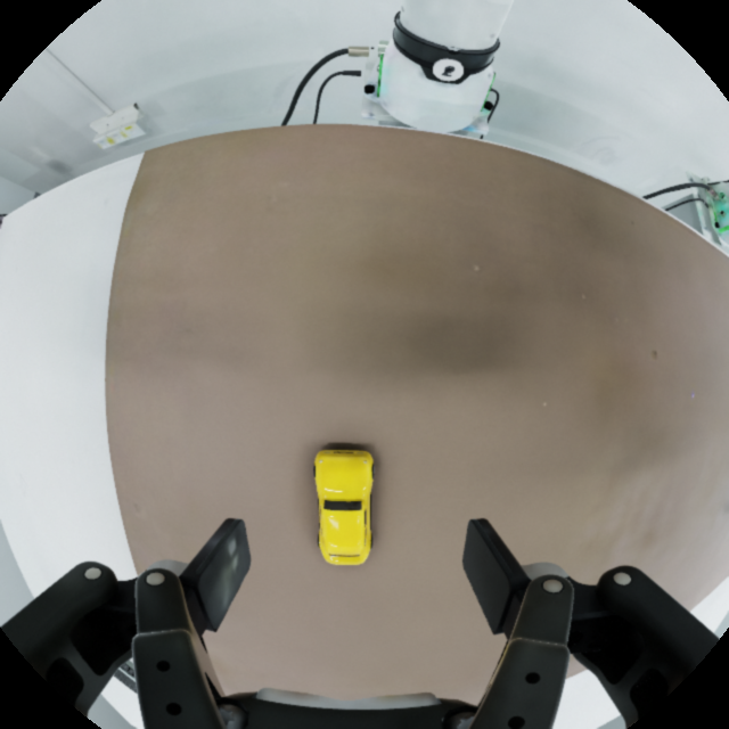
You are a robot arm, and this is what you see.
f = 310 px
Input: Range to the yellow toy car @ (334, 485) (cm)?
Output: 21.9 cm
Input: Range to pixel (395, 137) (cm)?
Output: 23.4 cm
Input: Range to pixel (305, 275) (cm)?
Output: 23.9 cm
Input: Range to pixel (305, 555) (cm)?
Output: 24.8 cm
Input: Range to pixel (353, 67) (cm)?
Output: 62.1 cm
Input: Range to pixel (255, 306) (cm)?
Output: 23.9 cm
